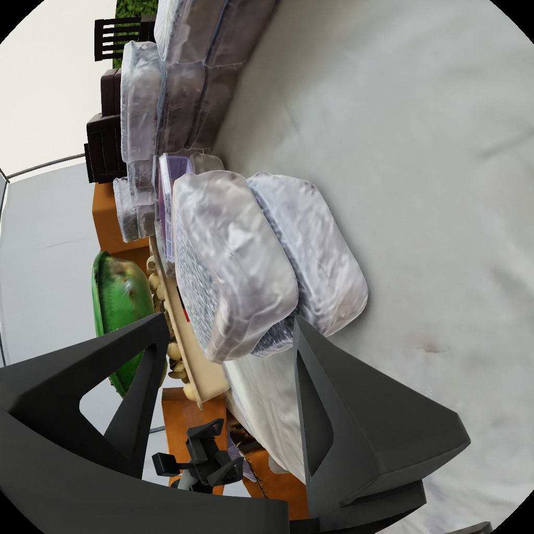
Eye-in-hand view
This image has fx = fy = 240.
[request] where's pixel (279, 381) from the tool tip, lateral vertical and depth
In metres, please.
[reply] Right by 0.031 meters, down by 0.165 meters, forward by 0.094 meters.
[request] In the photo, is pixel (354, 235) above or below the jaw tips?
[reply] Above.
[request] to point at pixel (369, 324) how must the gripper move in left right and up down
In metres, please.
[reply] Right by 0.075 meters, down by 0.016 meters.
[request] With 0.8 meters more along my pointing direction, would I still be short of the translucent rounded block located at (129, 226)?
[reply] No.
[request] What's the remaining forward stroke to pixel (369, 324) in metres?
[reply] 0.018 meters.
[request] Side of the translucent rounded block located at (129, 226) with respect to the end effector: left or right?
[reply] Left.
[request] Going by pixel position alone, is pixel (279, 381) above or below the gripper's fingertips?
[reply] Below.
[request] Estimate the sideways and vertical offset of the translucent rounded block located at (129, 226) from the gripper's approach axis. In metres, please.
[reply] Left by 0.269 meters, down by 0.047 meters.
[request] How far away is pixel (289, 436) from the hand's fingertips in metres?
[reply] 0.269 meters.
